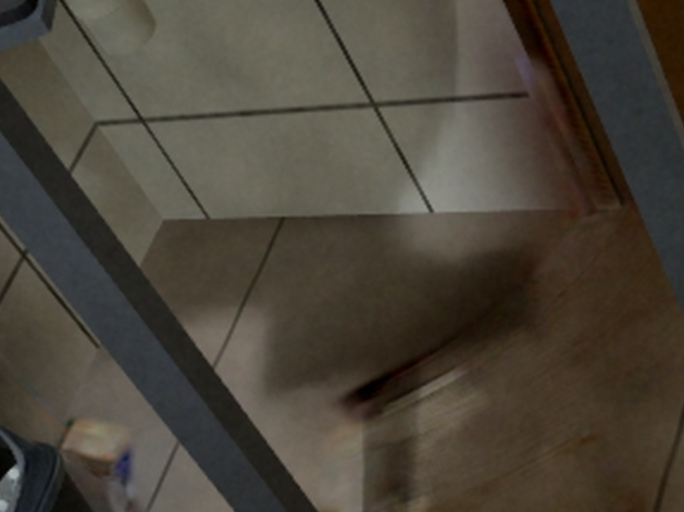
the surface at column 370, row 425 distance from lens (feet) ... 6
viewer distance to the surface at column 146, row 63 (feet) ... 6
the surface at column 206, row 20 observed depth (feet) ... 6
camera distance the surface at column 22, row 448 minus the surface at column 8, row 182 (feet) ... 2
the surface at column 206, row 51 distance from viewpoint (feet) ... 6
depth of the surface at column 406, row 260 (feet) ... 6
